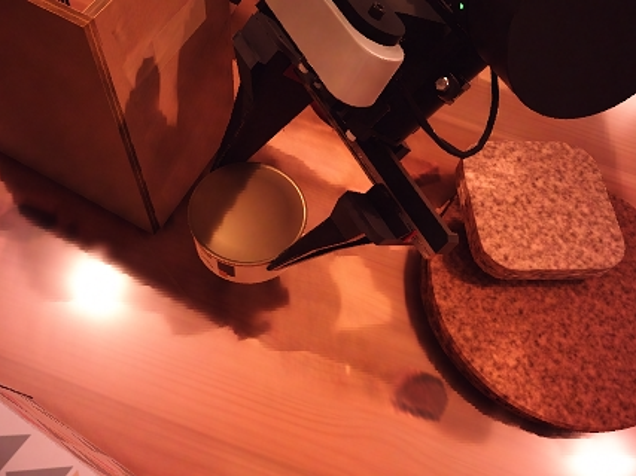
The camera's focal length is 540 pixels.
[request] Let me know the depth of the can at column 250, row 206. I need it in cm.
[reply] approximately 30.9 cm
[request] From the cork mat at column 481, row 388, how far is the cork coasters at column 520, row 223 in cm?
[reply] approximately 10.9 cm
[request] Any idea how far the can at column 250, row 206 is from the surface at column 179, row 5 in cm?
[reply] approximately 11.1 cm
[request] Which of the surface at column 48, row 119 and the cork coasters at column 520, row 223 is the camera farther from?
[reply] the cork coasters at column 520, row 223
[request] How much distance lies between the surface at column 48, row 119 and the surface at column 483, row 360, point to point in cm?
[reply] approximately 29.1 cm
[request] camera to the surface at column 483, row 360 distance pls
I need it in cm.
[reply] approximately 33.1 cm
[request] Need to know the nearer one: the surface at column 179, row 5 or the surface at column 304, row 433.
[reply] the surface at column 179, row 5
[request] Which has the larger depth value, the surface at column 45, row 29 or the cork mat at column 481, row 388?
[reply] the cork mat at column 481, row 388
